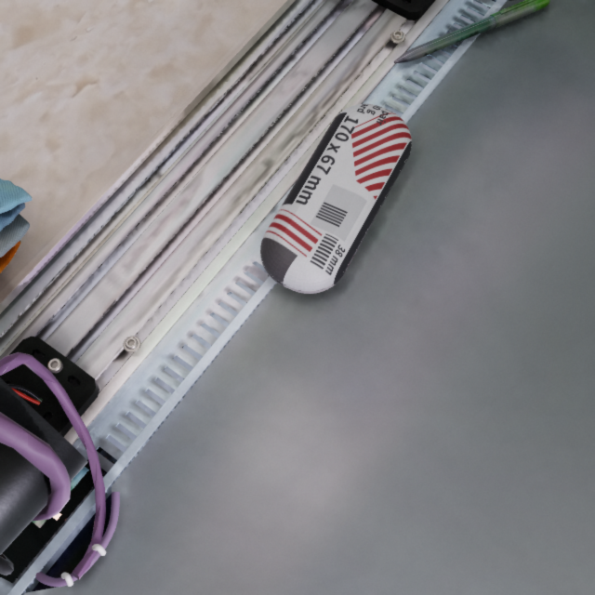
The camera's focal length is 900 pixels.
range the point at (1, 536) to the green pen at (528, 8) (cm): 65.1
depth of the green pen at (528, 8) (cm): 76.8
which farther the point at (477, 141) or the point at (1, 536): point at (477, 141)
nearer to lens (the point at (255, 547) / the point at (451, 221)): point at (255, 547)
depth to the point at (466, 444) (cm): 62.0
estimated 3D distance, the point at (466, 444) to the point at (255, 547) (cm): 16.0
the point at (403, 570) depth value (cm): 58.6
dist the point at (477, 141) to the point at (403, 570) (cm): 34.2
